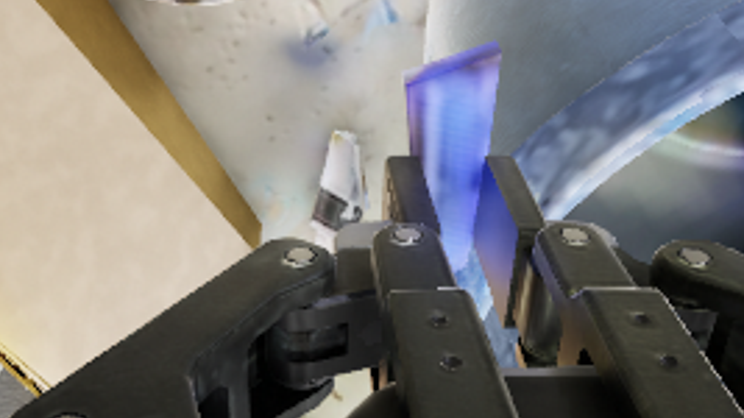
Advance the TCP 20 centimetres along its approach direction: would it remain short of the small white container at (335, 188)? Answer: Yes.
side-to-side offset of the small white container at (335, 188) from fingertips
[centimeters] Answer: 1.6 centimetres left.
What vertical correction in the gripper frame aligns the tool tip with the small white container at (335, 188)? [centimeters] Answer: 14.6 centimetres down.
